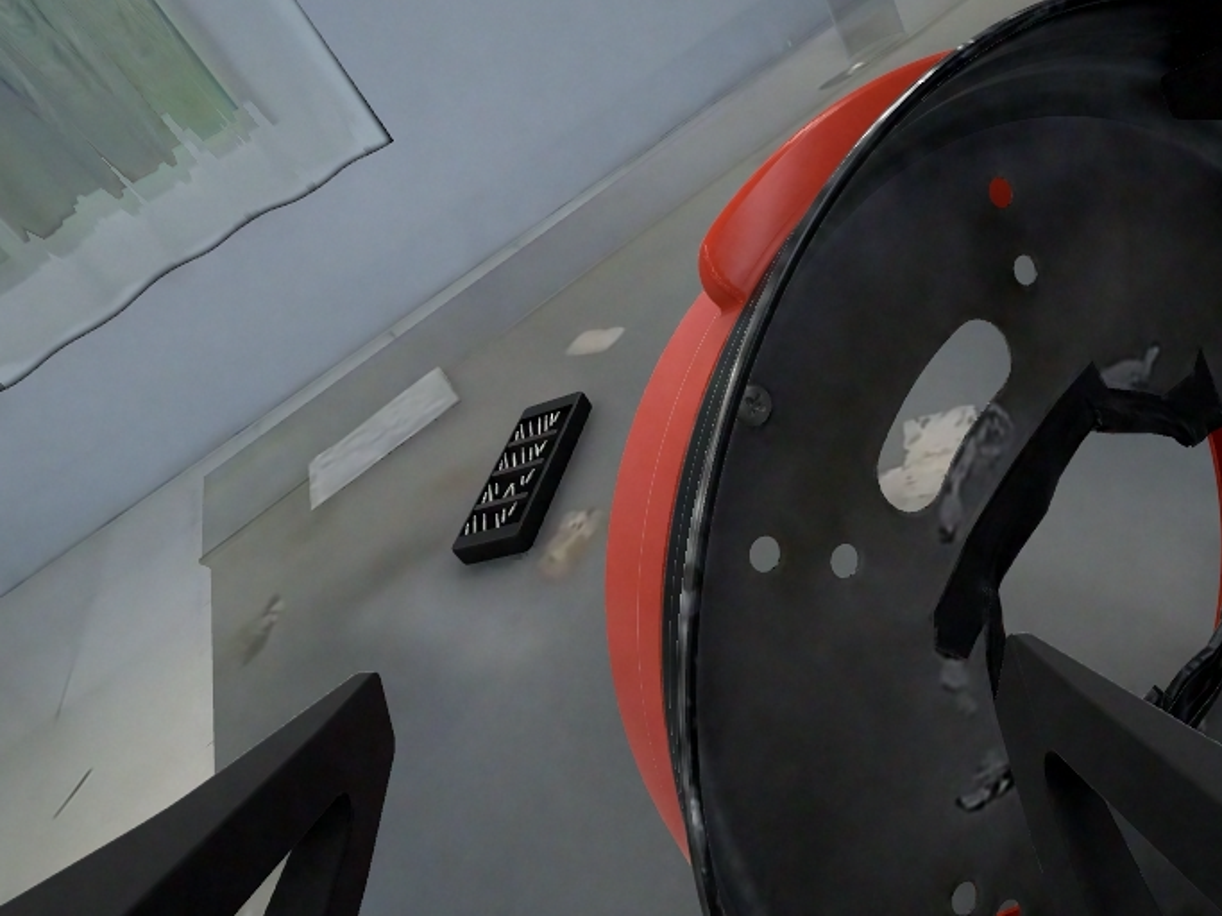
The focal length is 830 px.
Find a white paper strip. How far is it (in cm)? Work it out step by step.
Position in the image: (398, 424)
Edge pixels: (309, 487), (450, 382)
Apparent size = √((450 - 309)² + (487 - 382)²) = 176 px
Physical size ≈ 15.8 cm
Distance = focal length · physical size / apparent size = 830 · 15.8 / 176 = 74.5 cm
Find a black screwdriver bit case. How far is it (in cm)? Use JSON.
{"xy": [543, 437], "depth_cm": 59.1}
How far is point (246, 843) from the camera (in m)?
0.078
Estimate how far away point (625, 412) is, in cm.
59.7
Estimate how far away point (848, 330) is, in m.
0.158
